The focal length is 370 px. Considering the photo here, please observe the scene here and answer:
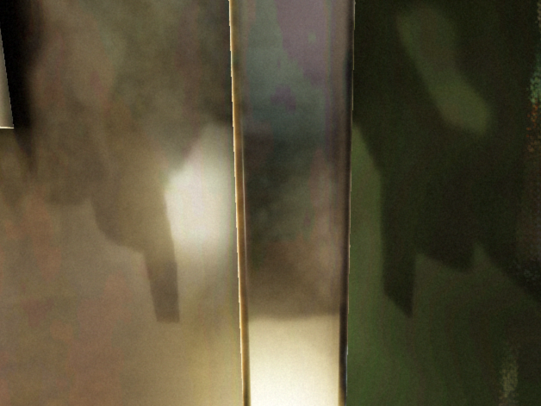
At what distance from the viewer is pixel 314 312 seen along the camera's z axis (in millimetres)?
66

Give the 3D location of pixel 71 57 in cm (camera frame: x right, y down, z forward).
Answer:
(-5.4, -3.8, 11.1)

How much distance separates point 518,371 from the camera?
0.286ft

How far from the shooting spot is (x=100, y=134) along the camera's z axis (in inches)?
4.42

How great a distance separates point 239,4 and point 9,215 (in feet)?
0.32

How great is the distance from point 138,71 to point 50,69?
2.4cm

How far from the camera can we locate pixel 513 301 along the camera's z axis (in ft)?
0.29

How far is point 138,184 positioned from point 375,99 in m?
0.08

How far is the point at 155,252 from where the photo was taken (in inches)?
4.48

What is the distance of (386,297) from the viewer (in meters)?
0.12

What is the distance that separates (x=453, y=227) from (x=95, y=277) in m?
0.11

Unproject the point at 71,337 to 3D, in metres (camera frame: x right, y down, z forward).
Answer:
(-0.062, 0.044, 0.119)

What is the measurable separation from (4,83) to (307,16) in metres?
0.09

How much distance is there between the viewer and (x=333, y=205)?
6.4cm

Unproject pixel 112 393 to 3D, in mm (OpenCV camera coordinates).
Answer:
(-50, 63, 119)

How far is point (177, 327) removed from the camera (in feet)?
0.38

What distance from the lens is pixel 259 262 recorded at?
65 mm
